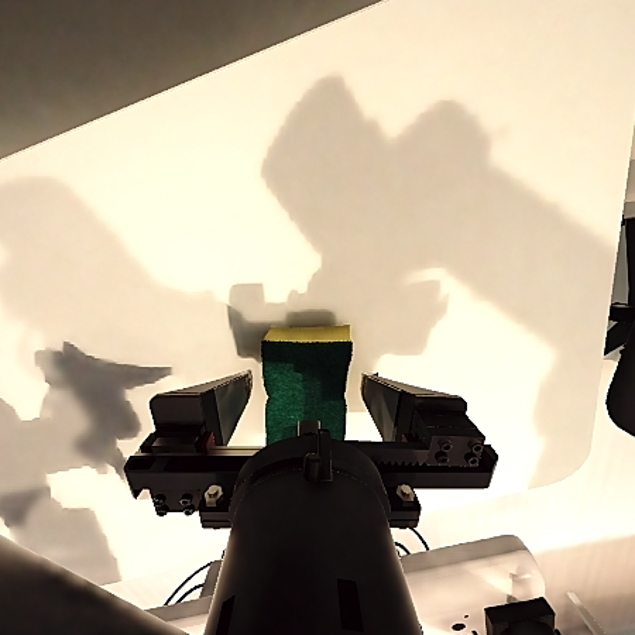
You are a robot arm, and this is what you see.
- Pixel <122, 265> and pixel <137, 477>: which of them is farther from the lens?
- pixel <122, 265>
- Please tell me the depth of pixel <182, 477> as seen from the camera. (Unit: inches) Roughly is fine.
- 4 in
- Compare the depth of pixel <254, 258> and pixel <174, 527>; which is closer to the camera?
- pixel <254, 258>
- What is the distance between the camera and pixel <261, 490> (inches)? Roughly is fine.
- 3 in
- Distance of pixel <86, 469> relative to pixel <254, 258> (inches)? Roughly is fine.
- 11 in
- What is the depth value of pixel <86, 469> (inches)? Roughly is fine.
- 9 in
